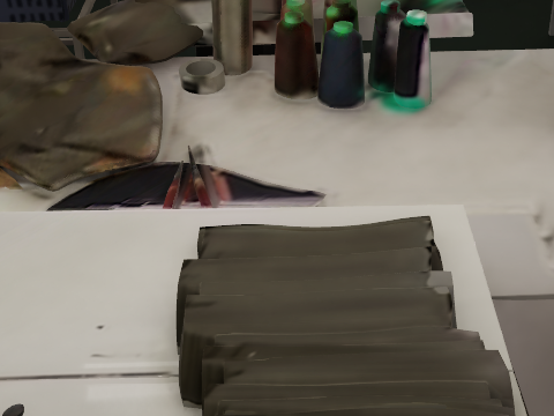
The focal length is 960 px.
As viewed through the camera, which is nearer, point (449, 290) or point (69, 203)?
point (449, 290)

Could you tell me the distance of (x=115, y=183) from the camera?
1.114 metres

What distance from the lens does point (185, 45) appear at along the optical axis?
141.7 cm

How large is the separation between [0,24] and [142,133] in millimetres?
361

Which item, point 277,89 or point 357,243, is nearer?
point 357,243

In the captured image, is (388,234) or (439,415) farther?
(388,234)

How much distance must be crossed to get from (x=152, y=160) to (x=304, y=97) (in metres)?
0.261

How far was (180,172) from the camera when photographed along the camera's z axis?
1112 mm

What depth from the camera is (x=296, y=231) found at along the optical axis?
0.889 metres

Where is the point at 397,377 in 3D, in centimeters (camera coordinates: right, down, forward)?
(8.9, 12.5, 71.1)

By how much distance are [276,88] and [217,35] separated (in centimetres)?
12.0

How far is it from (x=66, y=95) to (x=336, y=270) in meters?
0.539

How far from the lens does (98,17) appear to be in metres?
1.489

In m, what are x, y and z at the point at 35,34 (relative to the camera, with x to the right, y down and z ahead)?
(-0.345, -0.248, 1.359)

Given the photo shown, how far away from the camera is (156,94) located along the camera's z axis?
49.17 inches

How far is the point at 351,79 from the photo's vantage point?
1.268 metres

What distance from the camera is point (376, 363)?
2.369 feet

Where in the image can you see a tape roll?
(199,73)
